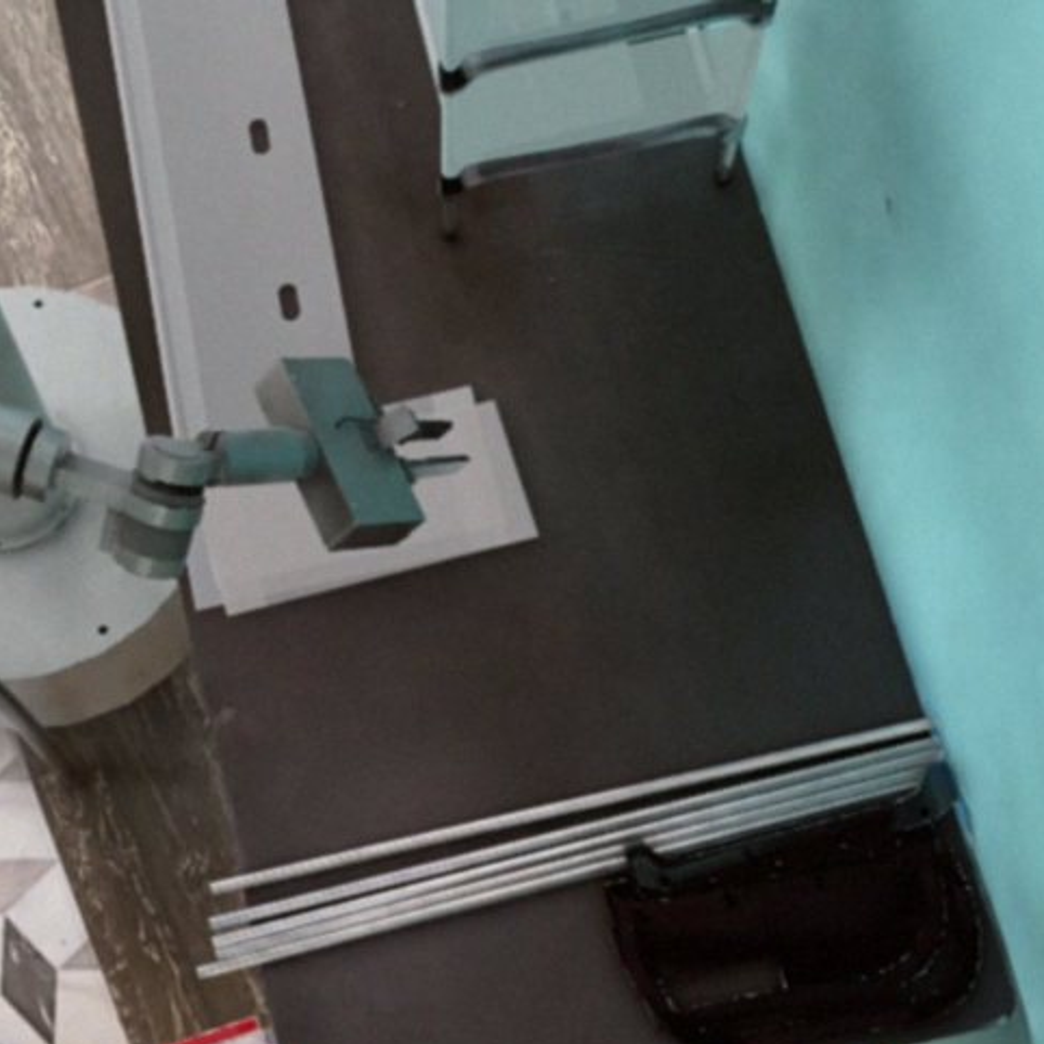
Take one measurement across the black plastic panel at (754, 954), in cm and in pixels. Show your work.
Physical size ≈ 30.0 cm
Endpoints: (628, 978), (976, 912)
Apparent size = √((976 - 628)² + (978 - 912)²) = 354 px
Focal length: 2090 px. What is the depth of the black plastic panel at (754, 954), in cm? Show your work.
Depth = focal length × physical size / apparent size = 2090 × 30.0 / 354 = 177.1 cm
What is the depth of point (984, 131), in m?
1.405
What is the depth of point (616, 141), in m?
1.885
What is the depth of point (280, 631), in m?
1.899
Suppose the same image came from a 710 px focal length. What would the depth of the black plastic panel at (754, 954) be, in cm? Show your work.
Depth = focal length × physical size / apparent size = 710 × 30.0 / 354 = 60.2 cm
